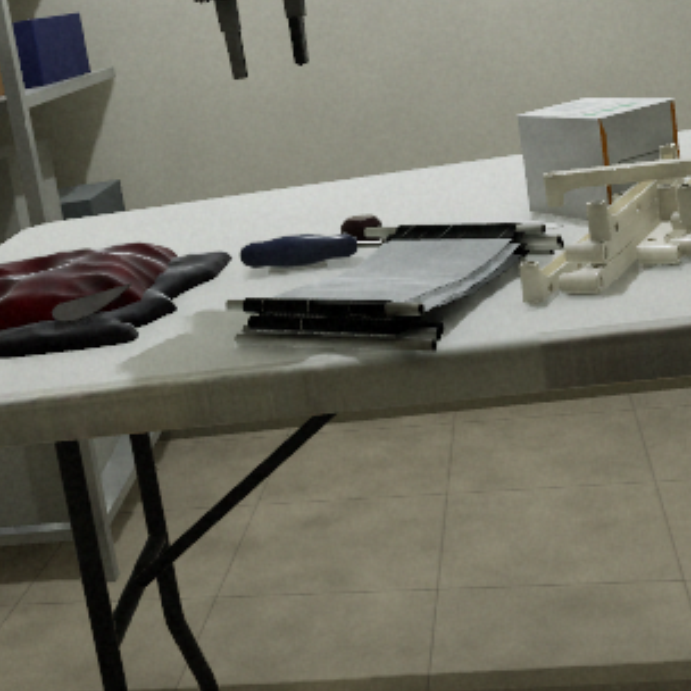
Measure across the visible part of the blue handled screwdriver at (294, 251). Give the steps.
Actual span: about 11.8 cm
Edges: (240, 251), (356, 251)
Apparent span = 356 - 240 = 116 px
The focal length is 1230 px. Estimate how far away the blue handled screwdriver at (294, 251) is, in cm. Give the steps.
Distance = focal length * actual span / apparent span = 1230 * 11.8 / 116 = 125.1 cm
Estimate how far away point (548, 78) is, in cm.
278.4
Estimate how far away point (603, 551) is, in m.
2.166
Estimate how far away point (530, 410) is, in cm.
288.5
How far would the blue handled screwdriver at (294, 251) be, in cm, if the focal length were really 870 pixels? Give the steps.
Distance = focal length * actual span / apparent span = 870 * 11.8 / 116 = 88.5 cm
